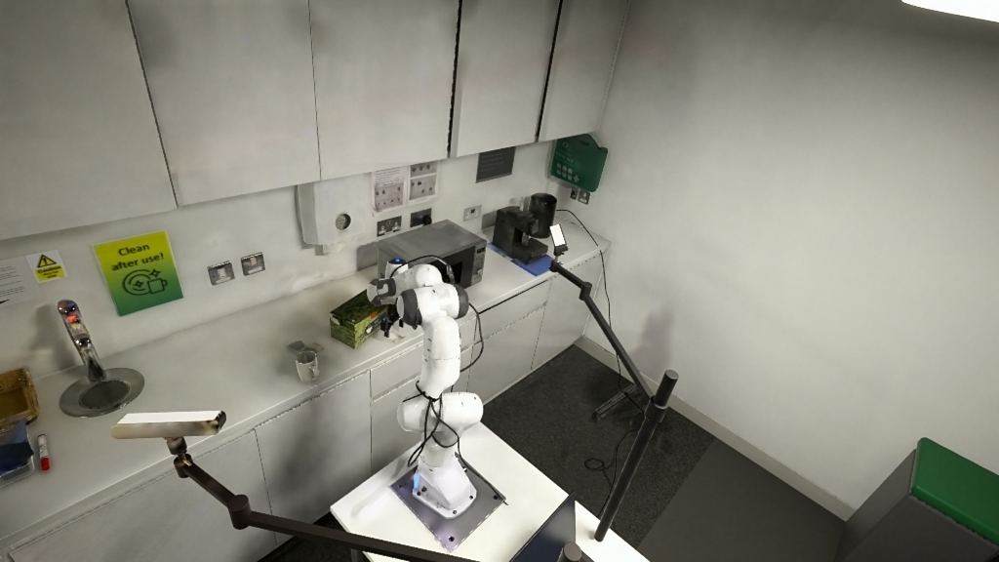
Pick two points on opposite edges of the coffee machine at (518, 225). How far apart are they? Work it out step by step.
True size ~ 26.5 cm
Edges: (494, 224), (538, 227)
Apparent size = sqrt((538 - 494)**2 + (227 - 224)**2) = 44 px
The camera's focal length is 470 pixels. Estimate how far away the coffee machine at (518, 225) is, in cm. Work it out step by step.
Depth = focal length * true size / apparent size = 470 * 26.5 / 44 = 283.1 cm
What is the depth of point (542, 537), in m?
1.28
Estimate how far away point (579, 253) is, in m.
2.86
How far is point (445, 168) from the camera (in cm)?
246.7
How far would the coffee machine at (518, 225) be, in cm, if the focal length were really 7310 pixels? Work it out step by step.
Depth = focal length * true size / apparent size = 7310 * 26.5 / 44 = 4402.6 cm
